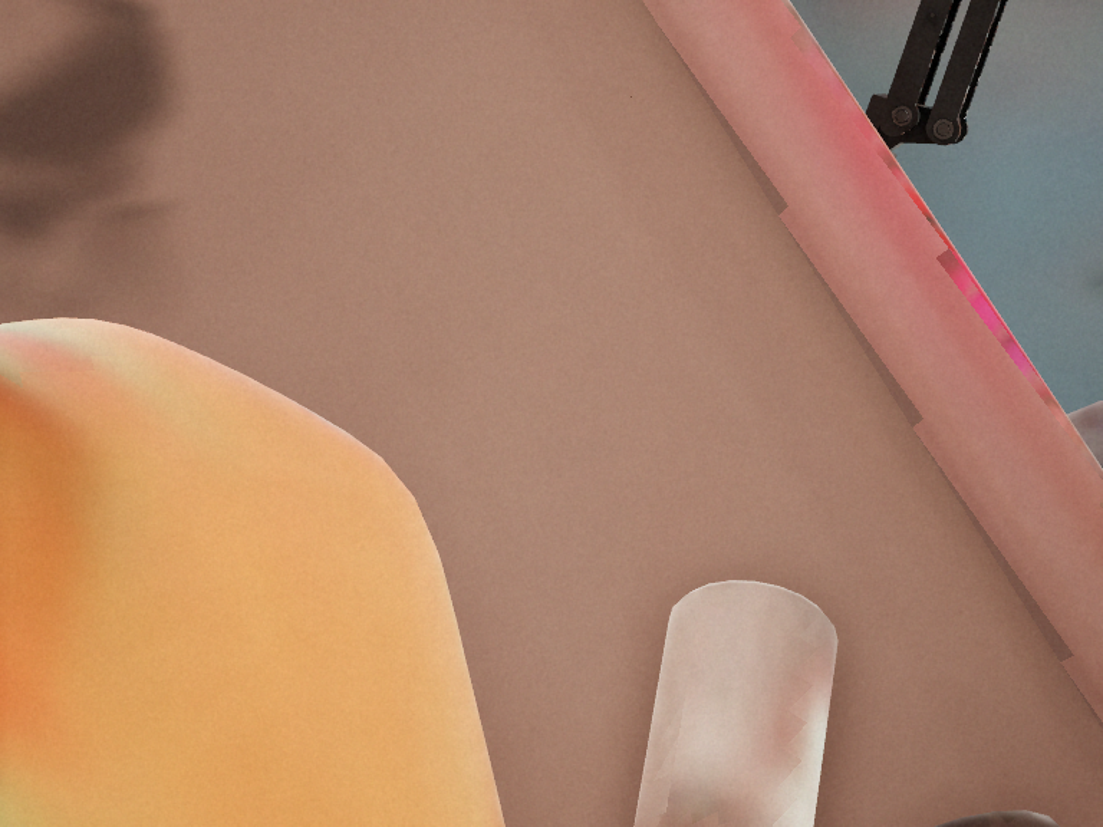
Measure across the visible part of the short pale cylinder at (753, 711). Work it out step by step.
Real size ≈ 2.4 cm
Opposite edges: (656, 698), (827, 721)
Apparent size = √((827 - 656)² + (721 - 698)²) = 173 px
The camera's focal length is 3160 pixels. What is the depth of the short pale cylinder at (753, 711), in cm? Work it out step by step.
Depth = focal length × real size / apparent size = 3160 × 2.4 / 173 = 43.8 cm
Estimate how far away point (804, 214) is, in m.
0.496
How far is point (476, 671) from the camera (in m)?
0.459
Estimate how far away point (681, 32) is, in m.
0.523
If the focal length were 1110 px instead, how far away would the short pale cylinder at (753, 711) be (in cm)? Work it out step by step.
Depth = focal length × real size / apparent size = 1110 × 2.4 / 173 = 15.4 cm
